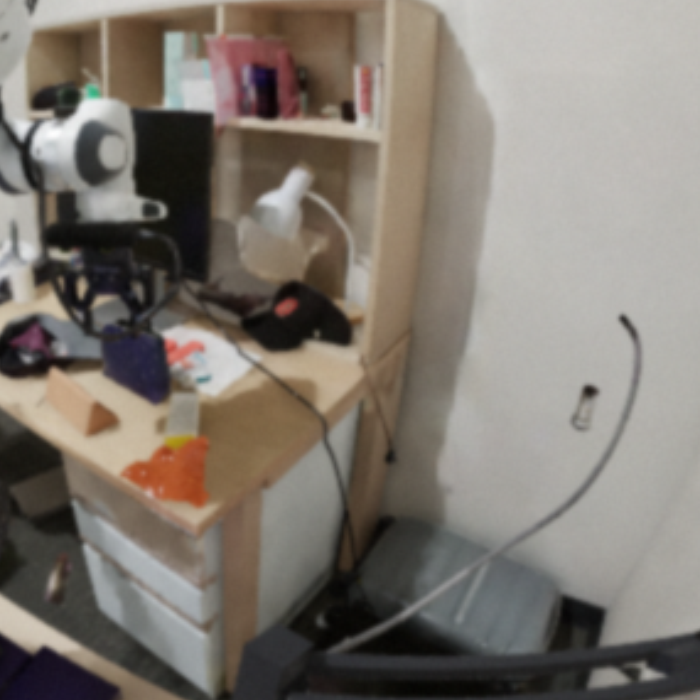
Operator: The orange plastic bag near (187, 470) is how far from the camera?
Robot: That's 0.83 m.
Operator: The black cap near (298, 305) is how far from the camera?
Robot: The depth is 1.27 m.
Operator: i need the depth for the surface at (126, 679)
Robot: 0.52 m, roughly.
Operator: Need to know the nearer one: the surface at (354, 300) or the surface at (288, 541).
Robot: It's the surface at (288, 541).
